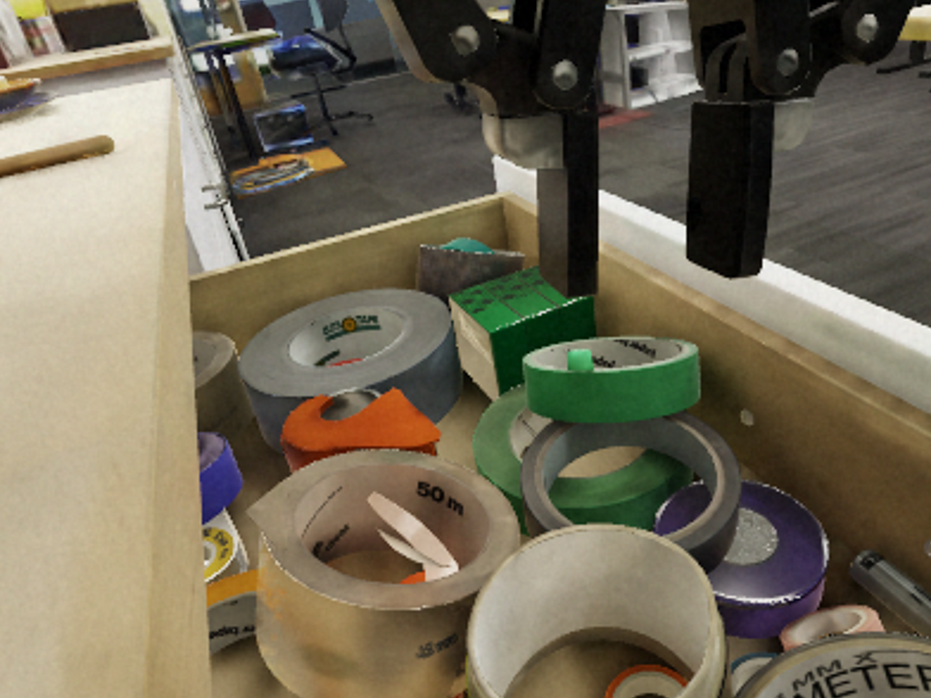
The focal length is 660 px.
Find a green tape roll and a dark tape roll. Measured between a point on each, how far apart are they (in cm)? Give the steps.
Green tape roll: at (578, 378), depth ≈ 31.0 cm
Dark tape roll: at (689, 449), depth ≈ 31.4 cm
Difference in the image plane ≈ 6.3 cm
Depth difference = 31.4 − 31.0 = 0.4 cm
Straight-line distance = √(difference in the image plane² + depth difference²) = √(6.3² + 0.4²) = 6.3 cm
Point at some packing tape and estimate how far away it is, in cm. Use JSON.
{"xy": [307, 601], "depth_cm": 22.4}
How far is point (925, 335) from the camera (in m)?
0.256
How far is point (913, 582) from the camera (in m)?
0.262
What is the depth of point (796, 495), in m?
0.321
